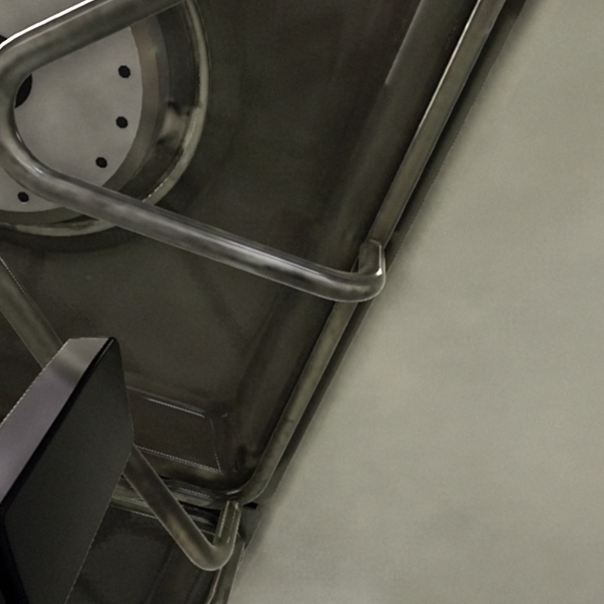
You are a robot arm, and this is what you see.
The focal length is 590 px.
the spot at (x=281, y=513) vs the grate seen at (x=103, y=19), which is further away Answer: the spot at (x=281, y=513)
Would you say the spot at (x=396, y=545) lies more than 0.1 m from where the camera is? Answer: yep
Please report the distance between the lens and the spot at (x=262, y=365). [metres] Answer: 0.205 m
